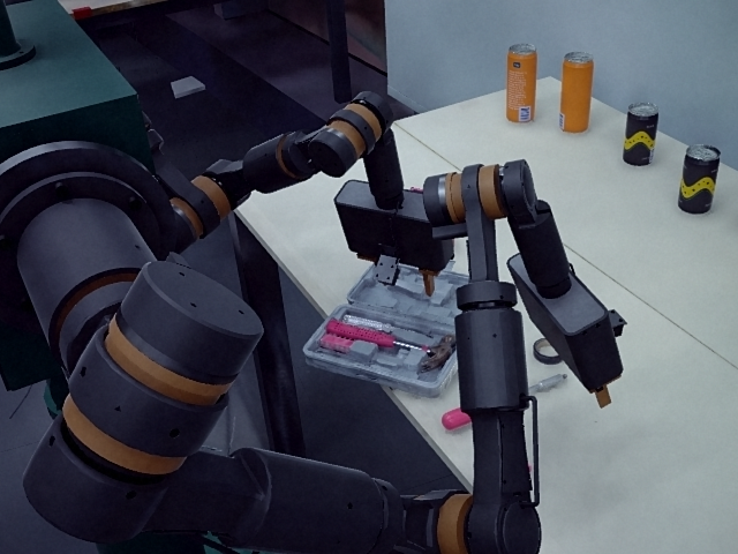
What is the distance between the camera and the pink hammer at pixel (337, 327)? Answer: 1.22 m
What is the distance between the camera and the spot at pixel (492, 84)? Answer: 2.19 m
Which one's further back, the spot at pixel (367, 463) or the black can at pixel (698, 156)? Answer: the spot at pixel (367, 463)
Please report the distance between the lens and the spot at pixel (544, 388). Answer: 1.12 m
